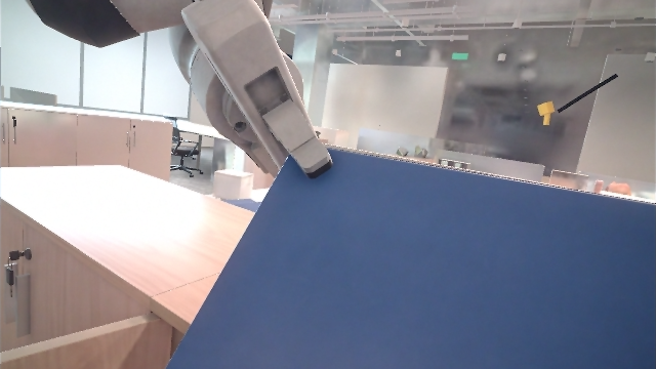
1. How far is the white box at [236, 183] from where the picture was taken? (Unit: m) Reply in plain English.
The camera is 1.549 m from the white box at [236, 183].
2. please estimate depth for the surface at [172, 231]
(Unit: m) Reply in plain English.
Somewhere near 0.687 m.
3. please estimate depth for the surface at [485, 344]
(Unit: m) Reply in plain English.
It's roughly 0.134 m from the lens.
